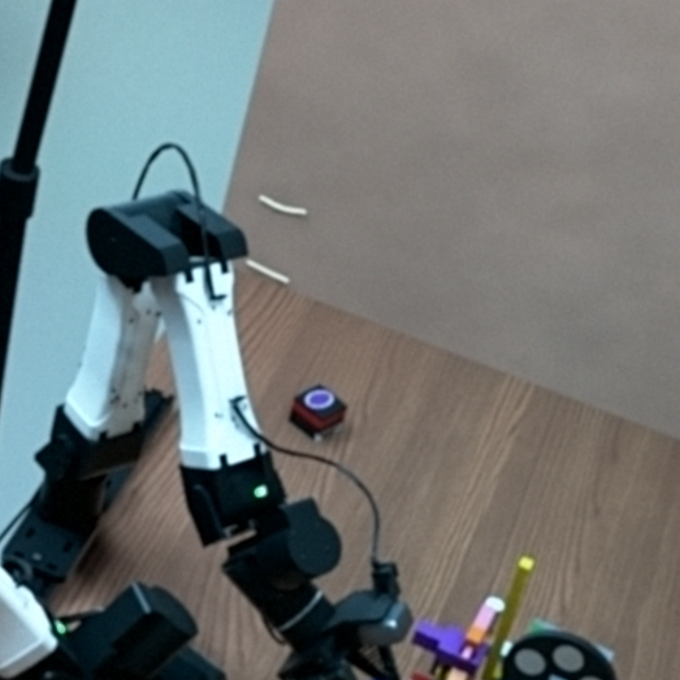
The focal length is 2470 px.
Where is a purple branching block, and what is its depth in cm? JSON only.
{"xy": [436, 640], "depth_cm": 219.9}
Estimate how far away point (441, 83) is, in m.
2.735
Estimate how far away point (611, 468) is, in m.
2.868
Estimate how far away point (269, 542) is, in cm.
222.0
